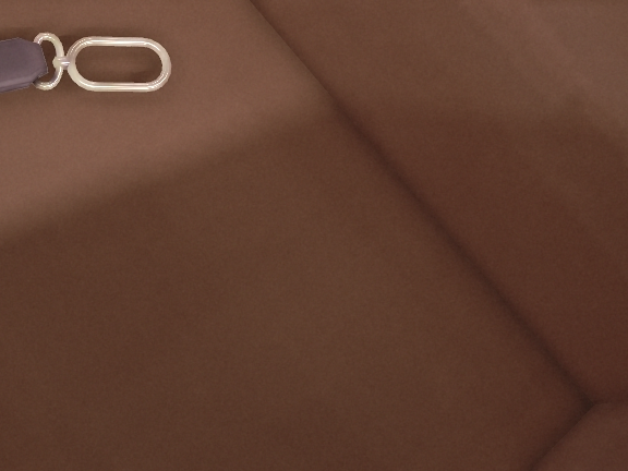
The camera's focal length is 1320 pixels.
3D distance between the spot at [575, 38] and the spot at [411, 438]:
217 millimeters
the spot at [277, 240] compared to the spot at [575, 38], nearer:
The spot at [575, 38]
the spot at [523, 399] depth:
596 millimeters
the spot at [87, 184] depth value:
566 millimeters
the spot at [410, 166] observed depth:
588 millimeters
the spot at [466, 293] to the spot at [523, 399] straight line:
54 millimeters
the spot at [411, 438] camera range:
579 millimeters
